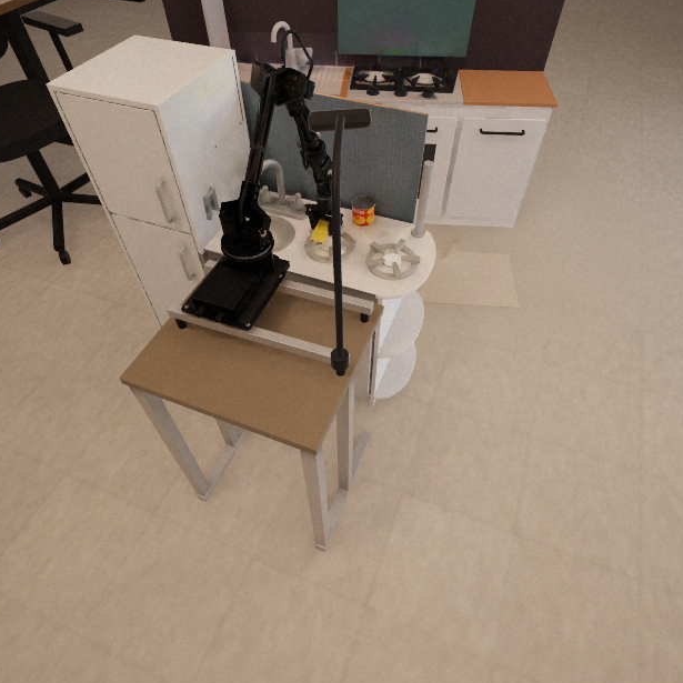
camera range to the refrigerator door near x=117, y=167 - 113.0 centimeters
camera distance the spot at x=206, y=89 minus the spot at x=335, y=212 - 44.7 centimeters
nearer the camera, the spot at x=365, y=224 or the spot at x=327, y=355 - the spot at x=327, y=355
distance camera to the spot at x=178, y=293 - 143.7 centimeters
more distant: the spot at x=500, y=196 or the spot at x=199, y=294 - the spot at x=500, y=196
